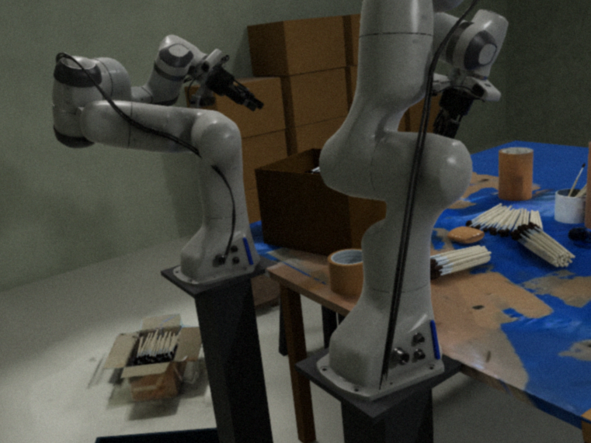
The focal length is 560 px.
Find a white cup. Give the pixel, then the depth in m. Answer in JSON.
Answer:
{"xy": [574, 213], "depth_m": 1.473}

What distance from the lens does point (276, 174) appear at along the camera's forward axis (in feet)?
4.817

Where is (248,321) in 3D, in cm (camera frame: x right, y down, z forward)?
(-12.1, 26.0, 146.7)

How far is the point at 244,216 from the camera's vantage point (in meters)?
1.402

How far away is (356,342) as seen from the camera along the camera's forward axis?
90.0 cm

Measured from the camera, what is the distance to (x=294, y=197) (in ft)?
4.760

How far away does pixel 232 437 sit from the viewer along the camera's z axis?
1.533 metres

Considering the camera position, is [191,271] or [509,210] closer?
[191,271]

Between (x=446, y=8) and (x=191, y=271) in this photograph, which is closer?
(x=446, y=8)

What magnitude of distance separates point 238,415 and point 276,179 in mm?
638

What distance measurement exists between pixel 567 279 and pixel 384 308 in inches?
20.09

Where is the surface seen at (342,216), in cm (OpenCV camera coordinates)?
(11.3, -1.3, 137.1)

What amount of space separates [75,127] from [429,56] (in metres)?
0.850

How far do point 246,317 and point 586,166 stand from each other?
1341mm

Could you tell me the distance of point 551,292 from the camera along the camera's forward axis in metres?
1.138

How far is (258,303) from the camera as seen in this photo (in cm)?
279.7

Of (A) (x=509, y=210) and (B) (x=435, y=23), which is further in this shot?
(A) (x=509, y=210)

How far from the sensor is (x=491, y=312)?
3.573 feet
